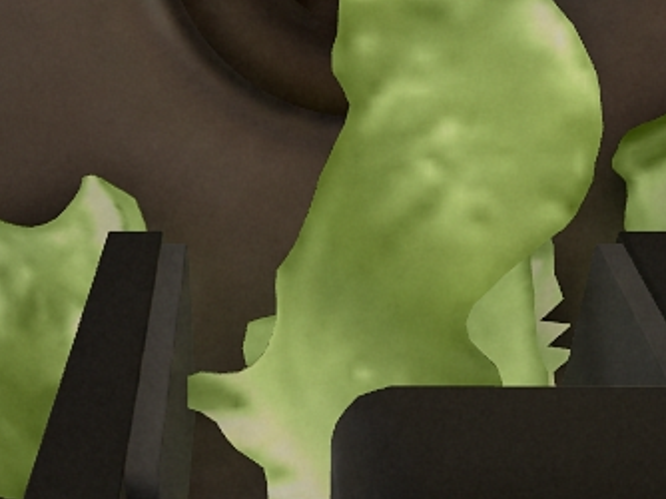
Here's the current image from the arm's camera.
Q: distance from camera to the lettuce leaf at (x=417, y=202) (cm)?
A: 11.1 cm
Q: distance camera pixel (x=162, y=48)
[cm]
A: 17.6 cm
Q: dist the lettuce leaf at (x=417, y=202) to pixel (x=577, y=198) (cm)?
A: 1.9 cm
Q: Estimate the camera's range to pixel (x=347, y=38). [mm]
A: 103 mm
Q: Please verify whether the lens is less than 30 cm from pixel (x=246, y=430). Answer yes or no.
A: yes
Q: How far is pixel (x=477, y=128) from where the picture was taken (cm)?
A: 11.3 cm
